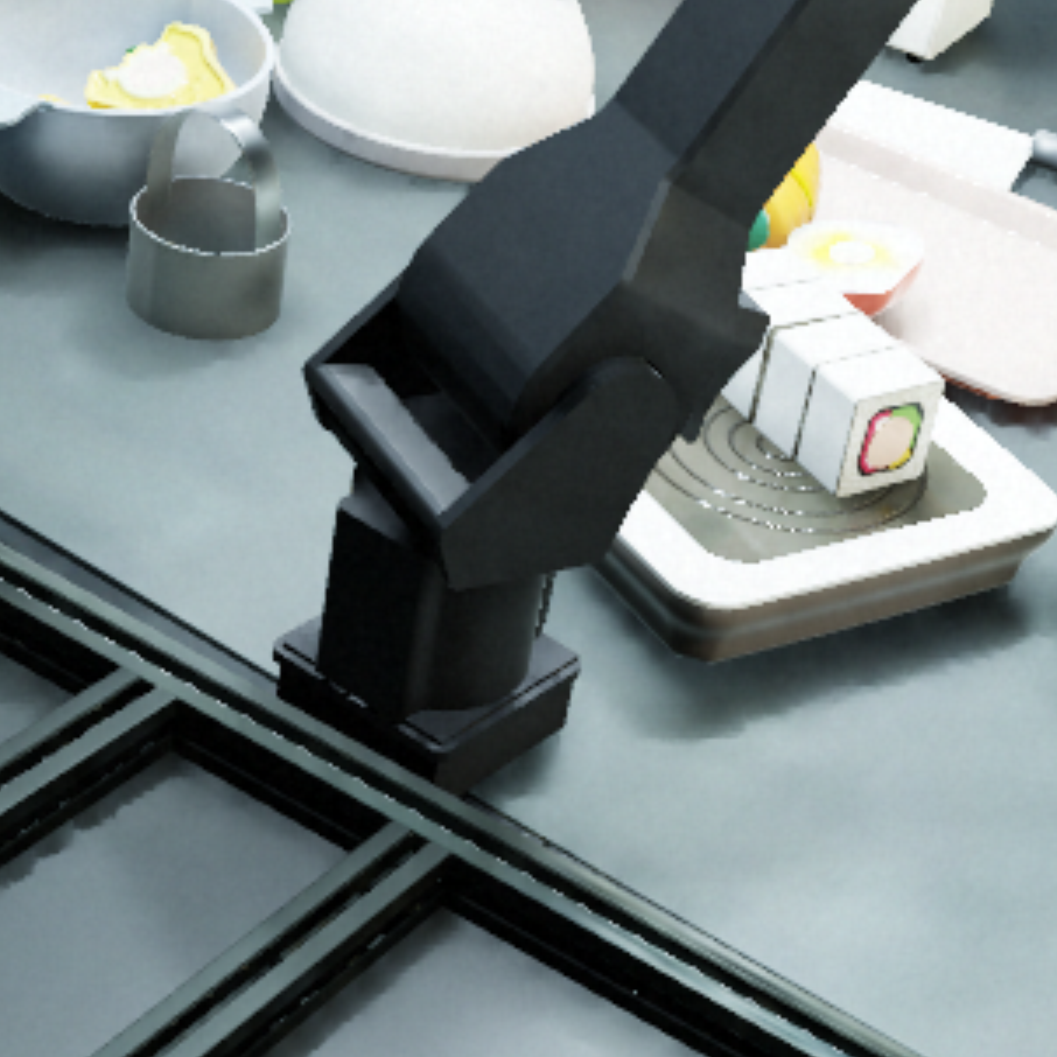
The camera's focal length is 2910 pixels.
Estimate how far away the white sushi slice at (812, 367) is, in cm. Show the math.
Real size ~ 5.0 cm
Opposite edges: (756, 430), (860, 315)
Size in pixels = sqrt((860 - 756)**2 + (430 - 315)**2) = 155 px
Depth = focal length * real size / size in pixels = 2910 * 5.0 / 155 = 93.9 cm
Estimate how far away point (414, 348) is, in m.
0.787
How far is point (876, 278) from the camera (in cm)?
106.1
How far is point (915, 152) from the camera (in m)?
1.209
